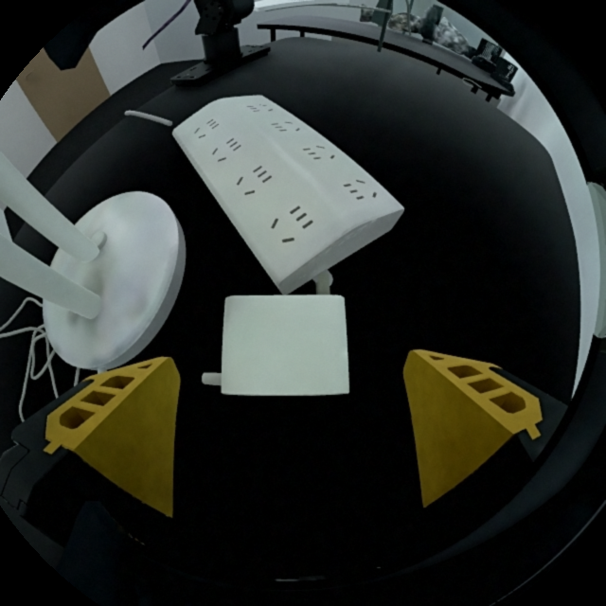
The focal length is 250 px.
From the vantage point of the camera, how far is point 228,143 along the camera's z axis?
161 mm

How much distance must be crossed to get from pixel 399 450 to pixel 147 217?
0.243m

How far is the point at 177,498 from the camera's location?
11.6 cm

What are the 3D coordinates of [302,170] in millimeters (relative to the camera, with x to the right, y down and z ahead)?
(0, -84, 146)

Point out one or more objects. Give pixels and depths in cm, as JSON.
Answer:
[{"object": "white power strip", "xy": [238, 137], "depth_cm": 16.0}, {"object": "white plug adapter", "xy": [316, 356], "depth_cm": 12.0}, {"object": "white desk lamp", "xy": [105, 296], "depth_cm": 14.0}]

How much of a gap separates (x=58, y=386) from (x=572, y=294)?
21.08 inches

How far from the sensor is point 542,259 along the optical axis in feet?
0.608

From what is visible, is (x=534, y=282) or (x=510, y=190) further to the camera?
(x=510, y=190)

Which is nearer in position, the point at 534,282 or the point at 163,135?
the point at 534,282

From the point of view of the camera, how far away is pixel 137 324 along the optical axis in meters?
0.135

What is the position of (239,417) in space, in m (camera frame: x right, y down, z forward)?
(-0.038, 0.068, 0.137)

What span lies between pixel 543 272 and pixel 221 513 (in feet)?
1.181

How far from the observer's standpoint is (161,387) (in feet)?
0.259

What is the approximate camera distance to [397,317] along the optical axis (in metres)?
0.159

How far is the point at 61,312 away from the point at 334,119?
1.070ft

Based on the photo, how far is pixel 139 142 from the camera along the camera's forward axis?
0.216 m

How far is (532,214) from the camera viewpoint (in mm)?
207

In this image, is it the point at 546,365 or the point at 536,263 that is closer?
the point at 546,365
